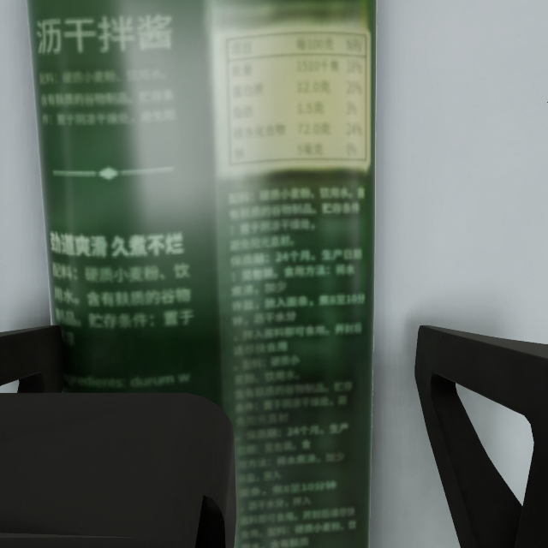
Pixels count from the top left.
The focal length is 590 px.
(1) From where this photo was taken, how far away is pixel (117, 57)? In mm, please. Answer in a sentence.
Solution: Relative to the camera, pixel (117, 57) sits at a depth of 132 millimeters.
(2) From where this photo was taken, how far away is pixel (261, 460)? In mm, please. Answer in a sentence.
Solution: Relative to the camera, pixel (261, 460) sits at a depth of 151 millimeters.
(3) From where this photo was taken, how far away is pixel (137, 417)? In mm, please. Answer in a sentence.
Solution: Relative to the camera, pixel (137, 417) sits at a depth of 64 millimeters.
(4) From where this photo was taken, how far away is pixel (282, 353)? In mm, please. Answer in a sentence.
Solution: Relative to the camera, pixel (282, 353) sits at a depth of 147 millimeters.
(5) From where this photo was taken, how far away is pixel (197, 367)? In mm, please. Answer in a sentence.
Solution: Relative to the camera, pixel (197, 367) sits at a depth of 145 millimeters.
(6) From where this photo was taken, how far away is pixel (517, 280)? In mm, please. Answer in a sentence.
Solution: Relative to the camera, pixel (517, 280) sits at a depth of 168 millimeters.
